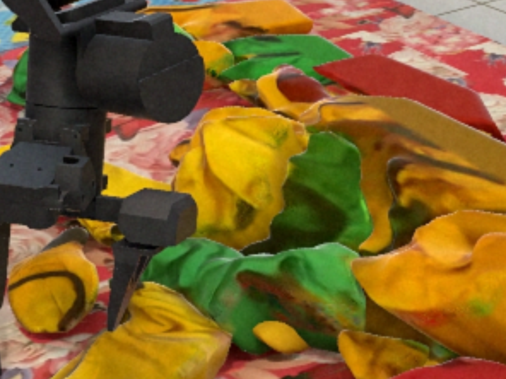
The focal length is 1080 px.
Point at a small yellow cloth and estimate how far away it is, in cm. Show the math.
Location: (53, 280)
Endpoints: (15, 316), (92, 262)
Apparent size = sqrt((92 - 15)^2 + (316 - 262)^2) = 94 px
True size: about 10.2 cm
Distance from the camera = focal length * true size / apparent size = 1080 * 10.2 / 94 = 117.2 cm
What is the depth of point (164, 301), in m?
1.08
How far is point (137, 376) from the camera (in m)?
0.98
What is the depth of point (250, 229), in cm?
116.8
